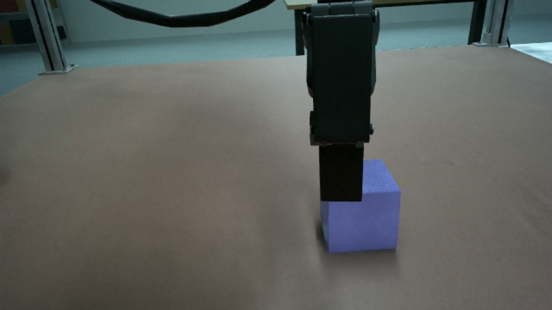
Give me the range from the camera to the point at <58, 63>. Tell me briefly.
Its depth is about 40.8 inches.
Give me the range from the camera to the point at <70, 242>. Tell me briefly.
Its depth is about 15.5 inches.
Give me the range from the camera to the point at <304, 194>. Tell me briefly.
Its depth is about 17.7 inches.
Give me the range from the camera to the point at <429, 297>. Tell me briefly.
Its depth is about 12.1 inches.
Give me the range from the camera to the point at <353, 157>. Tell me briefly.
Its depth is about 8.0 inches.
Give me the range from the camera to the point at <300, 170>. Tell me briefly.
Its depth is about 19.6 inches.
